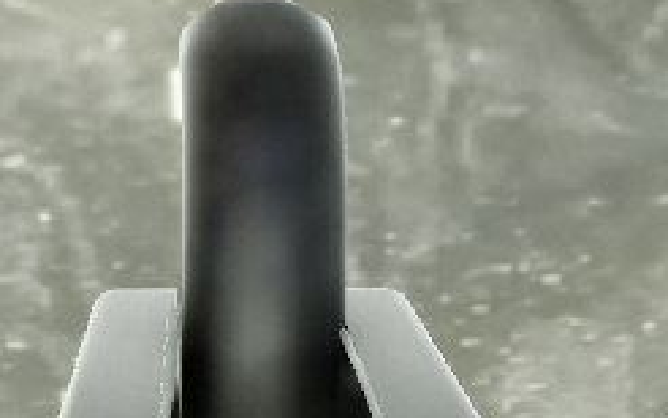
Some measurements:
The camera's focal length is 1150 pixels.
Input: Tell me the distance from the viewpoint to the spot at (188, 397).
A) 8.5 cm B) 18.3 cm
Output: A
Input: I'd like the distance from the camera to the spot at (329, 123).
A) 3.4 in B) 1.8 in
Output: A
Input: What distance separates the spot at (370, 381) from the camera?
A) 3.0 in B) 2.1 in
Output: A
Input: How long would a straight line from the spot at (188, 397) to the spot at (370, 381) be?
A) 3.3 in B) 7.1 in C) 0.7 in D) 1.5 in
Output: C
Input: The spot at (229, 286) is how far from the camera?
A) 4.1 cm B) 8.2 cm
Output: B
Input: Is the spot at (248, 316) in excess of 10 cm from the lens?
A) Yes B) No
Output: B
